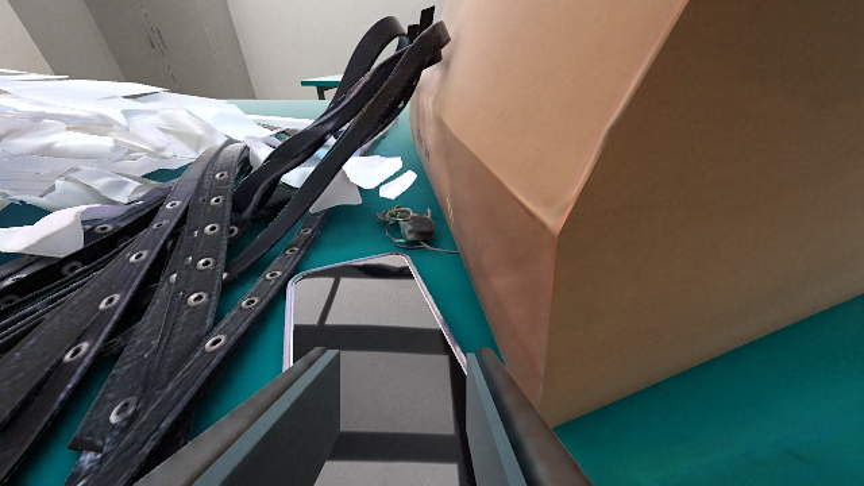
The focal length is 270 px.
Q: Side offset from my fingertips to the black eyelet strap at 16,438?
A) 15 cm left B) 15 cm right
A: A
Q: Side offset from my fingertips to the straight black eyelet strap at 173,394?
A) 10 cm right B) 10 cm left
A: B
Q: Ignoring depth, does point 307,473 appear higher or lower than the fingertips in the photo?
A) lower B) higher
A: A
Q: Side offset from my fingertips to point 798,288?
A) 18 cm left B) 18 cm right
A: B
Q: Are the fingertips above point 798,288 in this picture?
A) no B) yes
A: A
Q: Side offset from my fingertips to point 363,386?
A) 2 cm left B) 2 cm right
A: A
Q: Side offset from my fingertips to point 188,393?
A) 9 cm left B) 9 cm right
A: A
